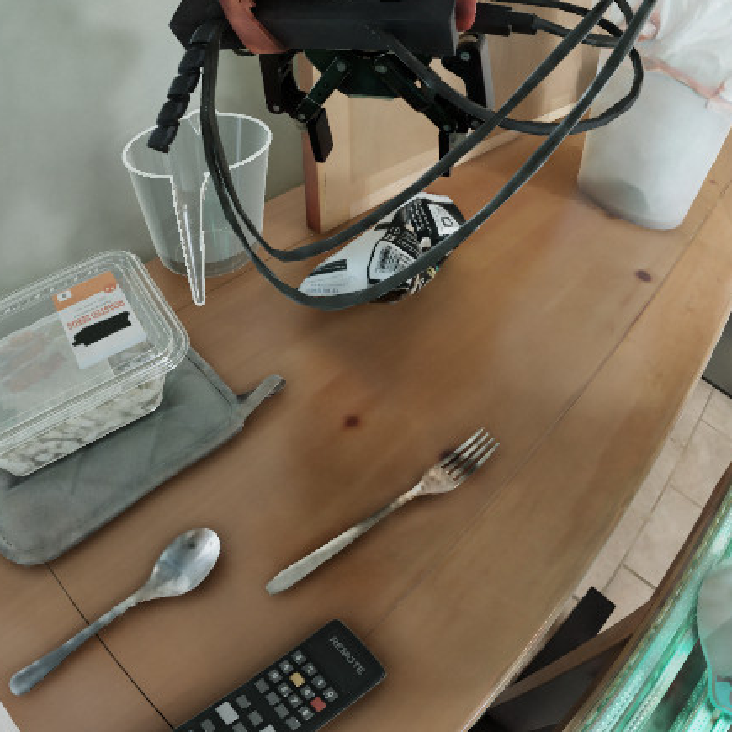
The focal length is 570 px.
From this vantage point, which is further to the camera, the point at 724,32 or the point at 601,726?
the point at 724,32

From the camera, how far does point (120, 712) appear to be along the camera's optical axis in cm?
26.5

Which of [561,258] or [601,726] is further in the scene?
[561,258]

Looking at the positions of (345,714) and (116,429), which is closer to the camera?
(345,714)

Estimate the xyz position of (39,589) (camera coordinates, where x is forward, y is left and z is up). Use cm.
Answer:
(30.9, 21.2, -14.6)

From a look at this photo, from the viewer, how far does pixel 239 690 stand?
26.7 centimetres

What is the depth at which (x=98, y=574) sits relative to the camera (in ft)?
1.058

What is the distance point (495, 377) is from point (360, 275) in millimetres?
137

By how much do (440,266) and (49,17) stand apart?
1.373ft

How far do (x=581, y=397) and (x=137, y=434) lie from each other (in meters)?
0.349

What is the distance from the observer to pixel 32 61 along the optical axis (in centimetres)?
35.1

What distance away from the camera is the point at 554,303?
0.527 m

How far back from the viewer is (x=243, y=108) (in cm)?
55.2

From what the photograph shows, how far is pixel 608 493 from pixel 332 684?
0.785 ft

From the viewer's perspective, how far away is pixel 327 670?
0.279 m

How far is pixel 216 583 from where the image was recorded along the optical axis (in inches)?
12.93

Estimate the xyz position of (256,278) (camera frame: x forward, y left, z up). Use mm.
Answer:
(524, 103, 82)
